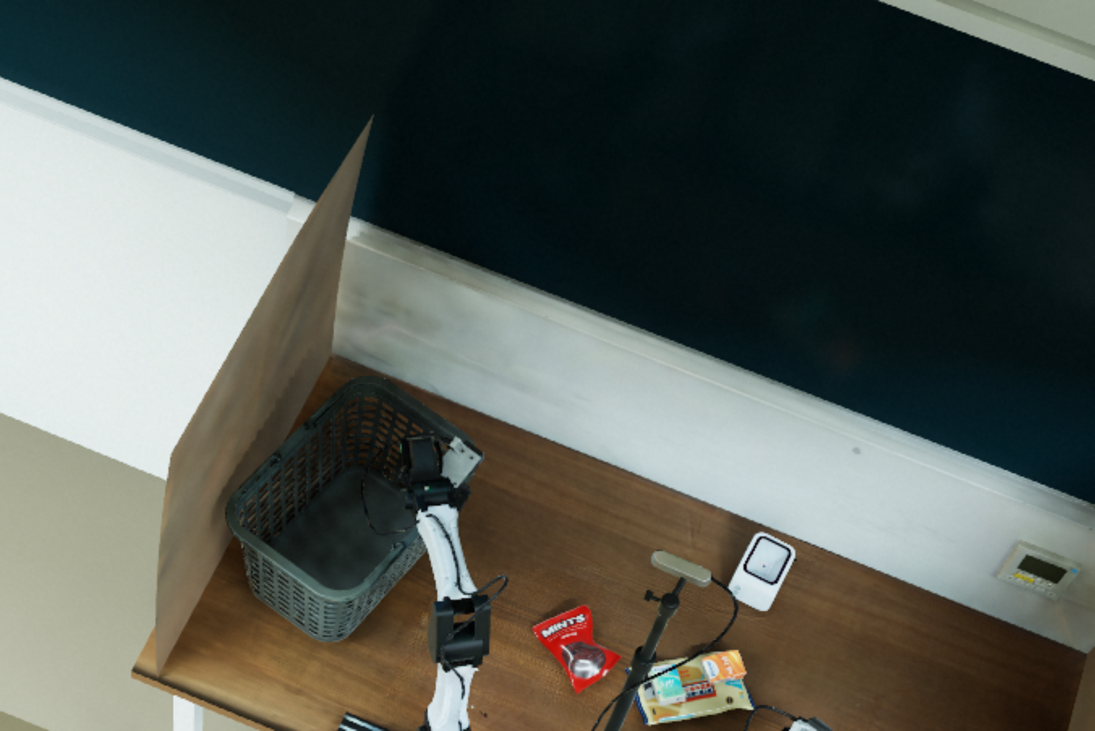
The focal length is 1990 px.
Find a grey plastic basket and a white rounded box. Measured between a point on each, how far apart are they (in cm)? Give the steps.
Grey plastic basket: at (336, 538), depth ~ 376.3 cm
White rounded box: at (760, 579), depth ~ 379.3 cm
Difference in the image plane ~ 81.1 cm
Depth difference = 379.3 - 376.3 = 3.0 cm
Distance = sqrt(difference in the image plane**2 + depth difference**2) = sqrt(81.1**2 + 3.0**2) = 81.2 cm
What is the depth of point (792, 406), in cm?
363.6
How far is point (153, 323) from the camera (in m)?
4.17
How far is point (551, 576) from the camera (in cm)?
381.3
